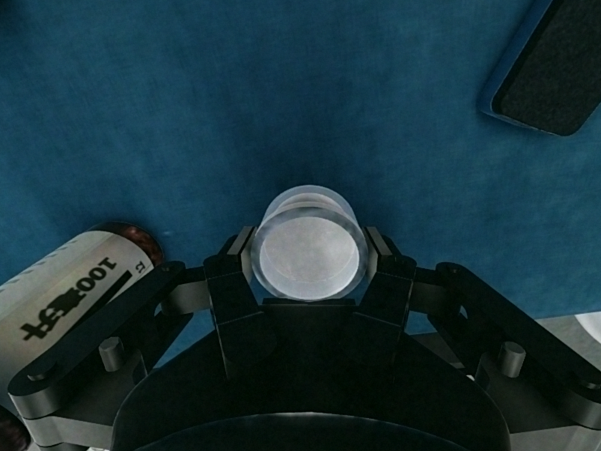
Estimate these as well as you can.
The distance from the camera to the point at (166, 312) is 110 mm.
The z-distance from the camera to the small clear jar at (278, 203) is 146 mm.
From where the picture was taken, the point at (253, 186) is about 197 mm away.
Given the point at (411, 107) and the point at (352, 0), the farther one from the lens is the point at (411, 107).
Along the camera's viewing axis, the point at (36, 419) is 62 mm out.
